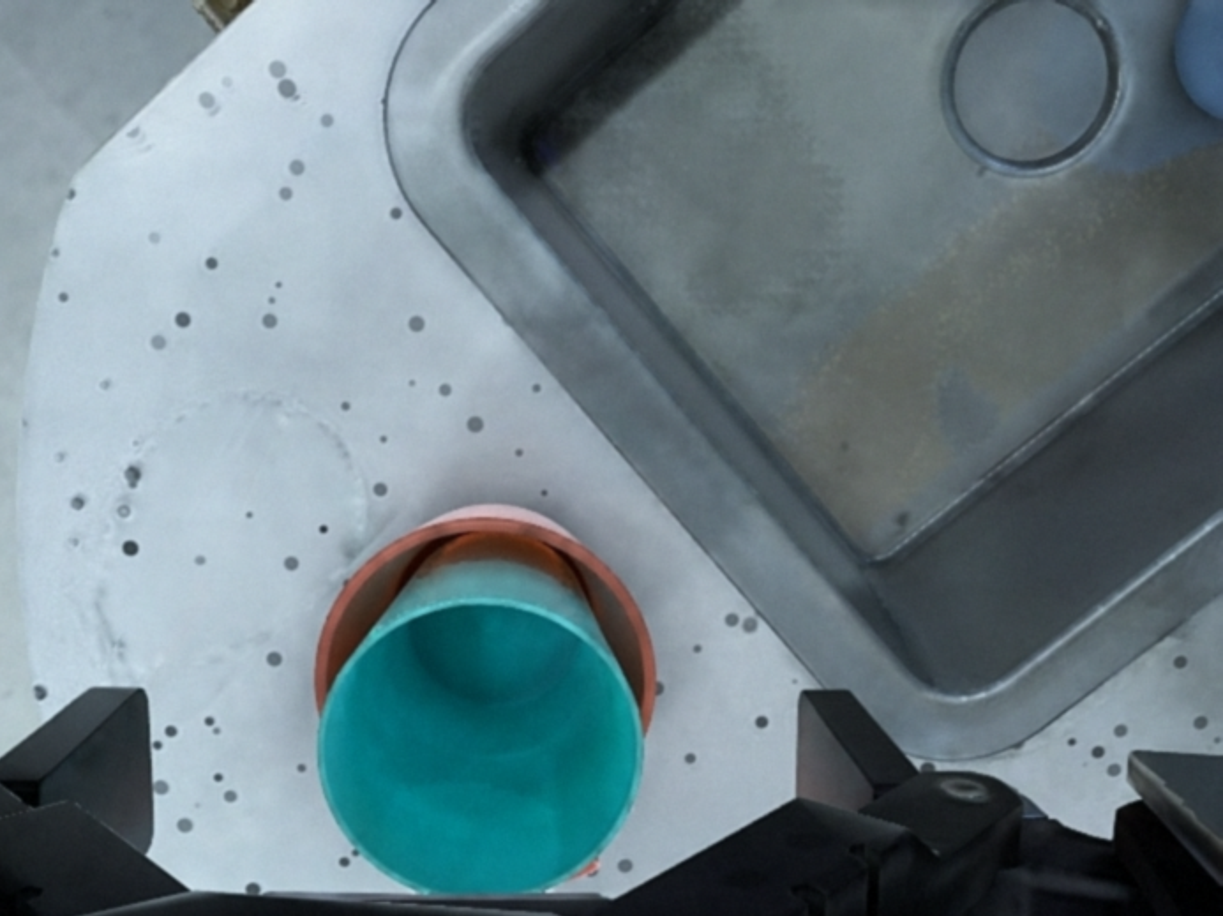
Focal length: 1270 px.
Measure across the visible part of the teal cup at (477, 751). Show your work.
Actual size ≈ 5.2 cm
Endpoints: (384, 873), (590, 607)
Apparent size = √((590 − 384)² + (873 − 607)²) = 336 px
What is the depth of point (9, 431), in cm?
81.1
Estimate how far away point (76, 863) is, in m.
0.10
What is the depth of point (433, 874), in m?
0.20
